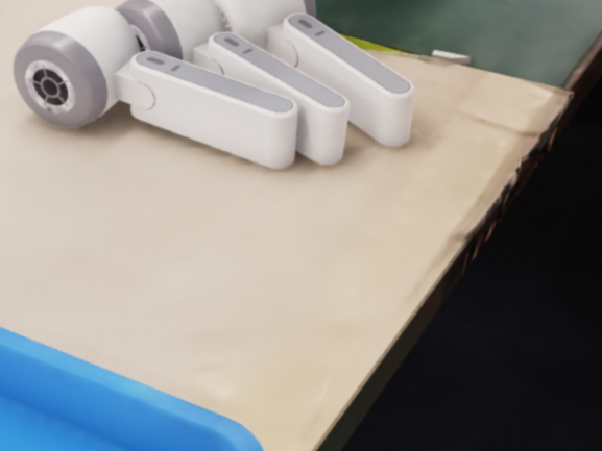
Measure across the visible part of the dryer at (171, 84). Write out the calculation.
Actual span ≈ 16.7 cm
Edge pixels: (15, 54), (298, 109)
Span in the image = √((298 − 15)² + (109 − 54)²) = 288 px
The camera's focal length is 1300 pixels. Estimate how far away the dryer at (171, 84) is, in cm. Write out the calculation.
Depth = focal length × actual span ÷ span in the image = 1300 × 16.7 ÷ 288 = 75.4 cm
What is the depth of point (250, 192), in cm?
71.7
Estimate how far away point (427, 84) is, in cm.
82.2
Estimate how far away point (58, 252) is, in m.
0.666
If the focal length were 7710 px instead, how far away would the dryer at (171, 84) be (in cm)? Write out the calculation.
Depth = focal length × actual span ÷ span in the image = 7710 × 16.7 ÷ 288 = 447.1 cm
